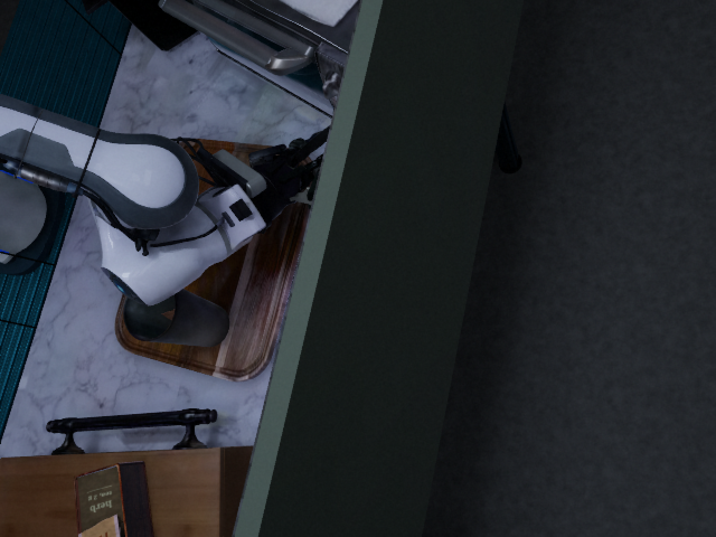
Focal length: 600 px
Prompt: For the tea caddy located at x=129, y=473 and the surface at x=132, y=5, which is farther from the camera?
A) the tea caddy located at x=129, y=473 B) the surface at x=132, y=5
Response: B) the surface at x=132, y=5

Prompt: Give me the range from the camera to the surface at x=586, y=484.
A) 0.8 m B) 3.1 m C) 1.5 m D) 0.4 m
Response: C) 1.5 m

Prompt: Going by depth from the camera, is the surface at x=557, y=179 the nearer one relative to the surface at x=145, y=86?
A) Yes B) No
Response: B) No

Prompt: Checking: how far is the surface at x=601, y=439 from my camera right now?
A) 1.5 m B) 0.9 m
Response: A) 1.5 m

Prompt: How far off is the surface at x=622, y=492 from whoever took this picture?
A) 3.0 m B) 6.0 m C) 1.5 m D) 0.7 m
Response: C) 1.5 m

